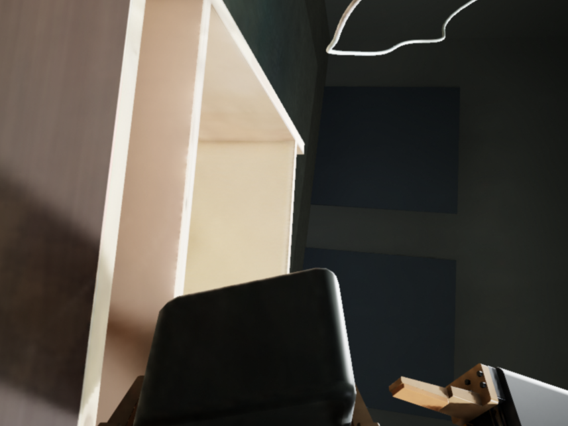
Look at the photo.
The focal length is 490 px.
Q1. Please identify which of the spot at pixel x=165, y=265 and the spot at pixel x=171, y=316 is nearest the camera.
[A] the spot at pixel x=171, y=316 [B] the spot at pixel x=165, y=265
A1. [A]

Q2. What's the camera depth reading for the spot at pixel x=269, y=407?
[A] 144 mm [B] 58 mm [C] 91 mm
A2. [A]

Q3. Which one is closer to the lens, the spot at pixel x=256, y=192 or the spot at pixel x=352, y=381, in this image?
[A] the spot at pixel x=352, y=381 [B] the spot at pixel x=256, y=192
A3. [A]

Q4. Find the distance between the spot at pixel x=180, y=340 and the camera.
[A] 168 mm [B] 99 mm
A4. [A]

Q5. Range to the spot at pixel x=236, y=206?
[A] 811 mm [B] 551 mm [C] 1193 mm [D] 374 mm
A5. [A]

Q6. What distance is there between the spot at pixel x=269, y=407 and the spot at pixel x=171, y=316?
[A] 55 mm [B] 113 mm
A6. [A]

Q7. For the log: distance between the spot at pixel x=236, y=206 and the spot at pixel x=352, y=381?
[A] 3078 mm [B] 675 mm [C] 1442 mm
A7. [B]

